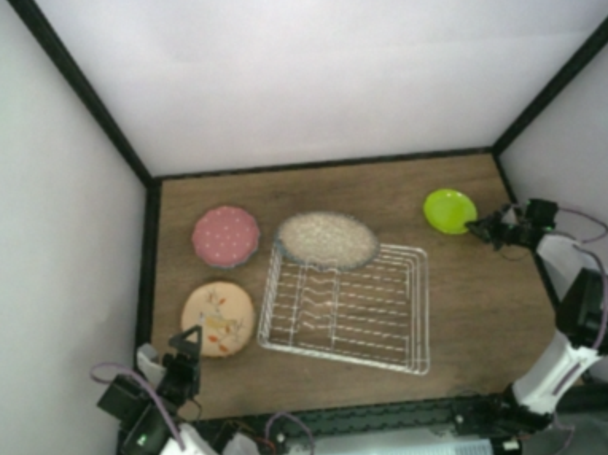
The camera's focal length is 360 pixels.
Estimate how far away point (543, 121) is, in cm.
103.7
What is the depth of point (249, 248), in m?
1.047
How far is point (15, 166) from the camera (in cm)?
60.7
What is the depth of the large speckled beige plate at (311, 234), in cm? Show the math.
Physical span: about 26.7 cm
Opposite edges: (274, 241), (378, 241)
Span in the image = 378 - 274 = 104 px
Depth = focal length * physical span / span in the image = 360 * 26.7 / 104 = 92.4 cm
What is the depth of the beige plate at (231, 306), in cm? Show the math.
Physical span: about 19.5 cm
Opposite edges: (217, 281), (217, 356)
Span in the image = 356 - 281 = 75 px
Depth = focal length * physical span / span in the image = 360 * 19.5 / 75 = 93.6 cm
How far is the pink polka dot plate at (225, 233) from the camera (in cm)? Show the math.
Physical span: about 19.1 cm
Opposite edges: (203, 259), (248, 214)
Span in the image = sqrt((248 - 203)^2 + (259 - 214)^2) = 64 px
Depth = focal length * physical span / span in the image = 360 * 19.1 / 64 = 107.4 cm
